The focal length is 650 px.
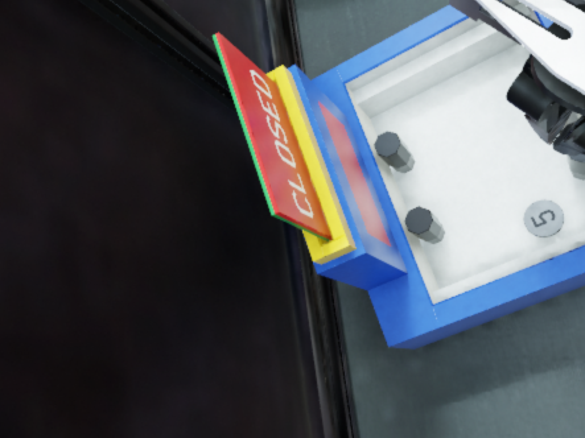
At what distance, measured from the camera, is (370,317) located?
0.511m

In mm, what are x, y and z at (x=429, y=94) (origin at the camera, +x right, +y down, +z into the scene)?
(105, -96, 506)

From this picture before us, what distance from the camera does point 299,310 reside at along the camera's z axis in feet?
1.709

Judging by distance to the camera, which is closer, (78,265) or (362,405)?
(78,265)

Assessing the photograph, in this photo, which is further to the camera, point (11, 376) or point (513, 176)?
point (513, 176)

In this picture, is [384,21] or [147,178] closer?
[147,178]

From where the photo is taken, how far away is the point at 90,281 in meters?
0.293

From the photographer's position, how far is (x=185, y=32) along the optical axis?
39.3cm

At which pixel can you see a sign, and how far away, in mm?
(259, 89), 346 mm

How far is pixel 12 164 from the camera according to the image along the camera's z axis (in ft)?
0.872

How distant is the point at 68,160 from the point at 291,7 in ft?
1.152

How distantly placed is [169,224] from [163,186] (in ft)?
0.073

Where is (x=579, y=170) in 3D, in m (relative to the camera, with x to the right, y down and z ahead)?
(0.186, -0.031, 0.427)

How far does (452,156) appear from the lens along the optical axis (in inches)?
19.27

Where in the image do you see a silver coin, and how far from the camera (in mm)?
(543,214), 452 mm

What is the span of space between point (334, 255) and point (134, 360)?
0.383ft

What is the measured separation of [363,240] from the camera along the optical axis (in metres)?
0.357

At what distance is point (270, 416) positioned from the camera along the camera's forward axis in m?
0.423

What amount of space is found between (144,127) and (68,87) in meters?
0.060
